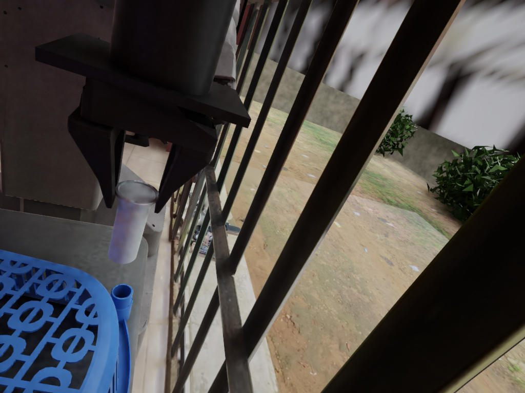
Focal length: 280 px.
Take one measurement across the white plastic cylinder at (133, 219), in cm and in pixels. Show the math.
True size ≈ 7.0 cm
Edges: (129, 263), (138, 180)
Apparent size = √((138 - 129)² + (263 - 180)²) = 83 px
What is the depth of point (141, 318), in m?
0.721
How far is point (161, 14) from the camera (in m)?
0.126
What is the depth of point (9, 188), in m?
0.530
